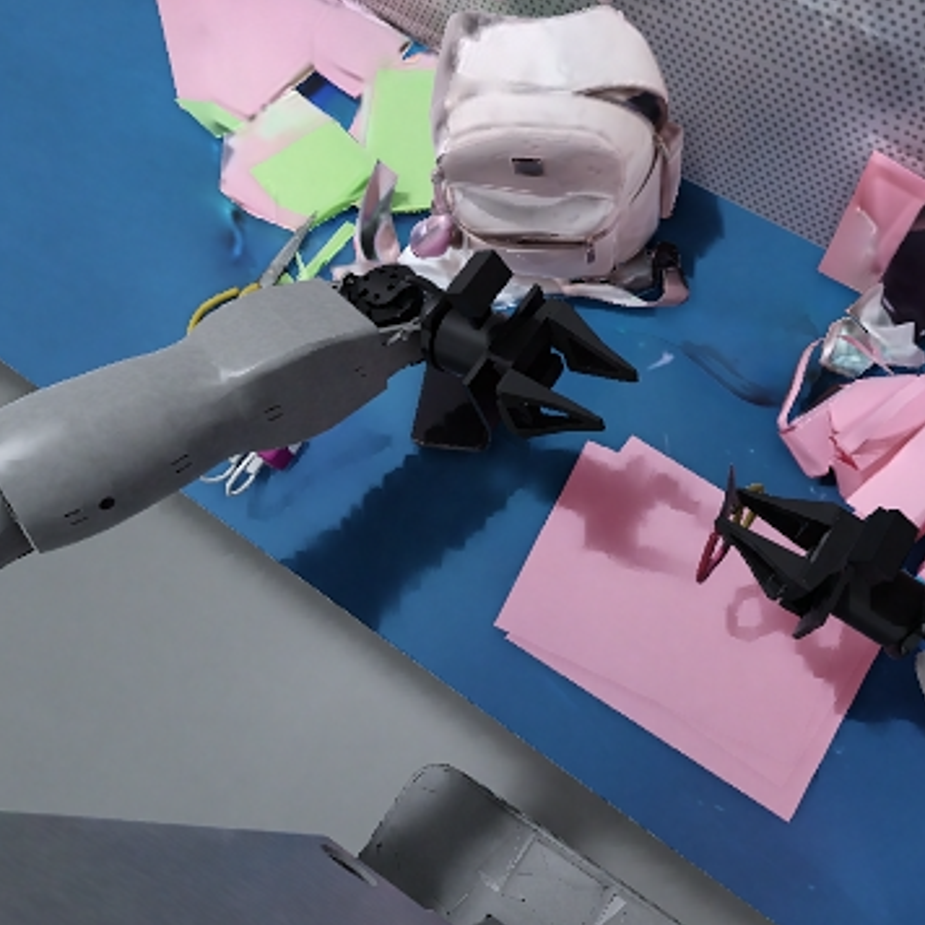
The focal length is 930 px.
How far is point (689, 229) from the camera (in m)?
1.05
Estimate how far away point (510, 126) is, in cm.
81.8
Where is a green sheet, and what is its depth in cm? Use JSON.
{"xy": [320, 164], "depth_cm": 109.2}
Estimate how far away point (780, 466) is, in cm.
93.0
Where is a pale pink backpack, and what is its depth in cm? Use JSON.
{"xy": [567, 180], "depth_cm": 87.8}
